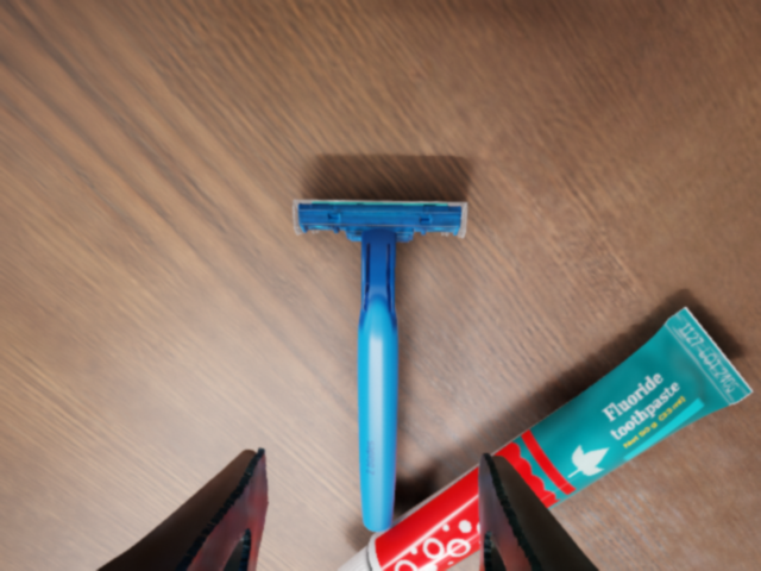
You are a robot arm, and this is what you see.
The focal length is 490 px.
L/R offset to point <567, 276> from the tips?

right: 2.1 inches

Where does point <357, 547> sit laterally compared with the fingertips?

left: 0.3 inches

What side-to-side motion aligns the claw with point <684, 551>?

right: 4.4 inches

the depth at the blue razor at <377, 275>?

4.7 inches

How far must you still advance to be level with point <567, 276>?

2.2 inches

